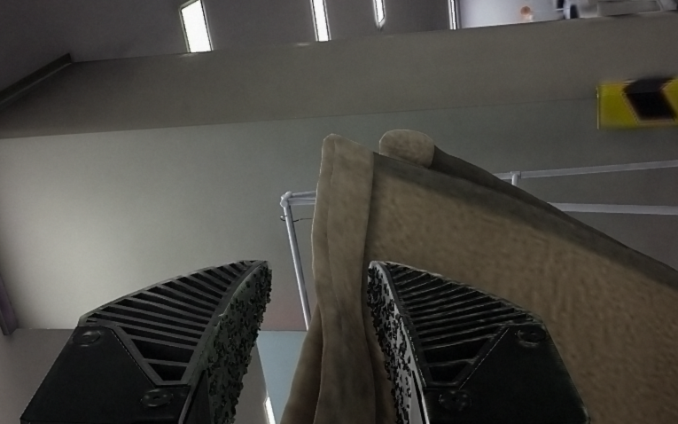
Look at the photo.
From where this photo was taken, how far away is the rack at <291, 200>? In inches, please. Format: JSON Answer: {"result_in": 79.0}
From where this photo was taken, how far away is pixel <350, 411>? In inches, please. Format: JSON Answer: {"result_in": 6.7}
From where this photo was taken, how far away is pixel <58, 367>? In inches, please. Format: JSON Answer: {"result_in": 5.5}
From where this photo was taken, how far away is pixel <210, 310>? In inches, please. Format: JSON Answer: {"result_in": 6.4}
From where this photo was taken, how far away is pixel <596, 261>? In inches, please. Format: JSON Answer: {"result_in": 10.3}
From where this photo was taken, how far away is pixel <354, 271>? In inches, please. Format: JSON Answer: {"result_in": 8.4}
